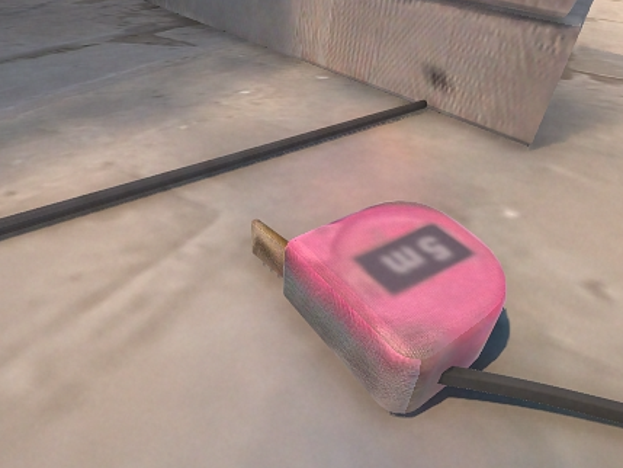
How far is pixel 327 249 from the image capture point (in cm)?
14.6

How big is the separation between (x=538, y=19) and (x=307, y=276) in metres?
0.242

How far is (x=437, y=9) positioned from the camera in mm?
319

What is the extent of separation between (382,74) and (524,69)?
4.64 inches

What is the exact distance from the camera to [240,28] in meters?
0.496

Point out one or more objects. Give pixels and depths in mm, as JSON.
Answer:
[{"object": "pink tape measure", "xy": [439, 301], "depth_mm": 129}, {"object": "long dark grey strand", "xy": [106, 195], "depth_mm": 206}]

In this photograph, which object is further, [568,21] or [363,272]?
[568,21]

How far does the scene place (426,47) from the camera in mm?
335

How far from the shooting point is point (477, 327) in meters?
0.126

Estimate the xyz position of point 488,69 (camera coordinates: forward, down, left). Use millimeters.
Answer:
(305, -112, -121)

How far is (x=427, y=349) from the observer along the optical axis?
115mm

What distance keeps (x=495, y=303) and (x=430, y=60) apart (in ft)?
0.839

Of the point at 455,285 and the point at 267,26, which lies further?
the point at 267,26

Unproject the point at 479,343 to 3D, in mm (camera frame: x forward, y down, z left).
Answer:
(134, 34, -52)

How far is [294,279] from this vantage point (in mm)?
151

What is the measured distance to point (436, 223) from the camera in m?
0.163

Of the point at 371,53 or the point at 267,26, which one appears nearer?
the point at 371,53

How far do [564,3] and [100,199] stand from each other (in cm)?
27.5
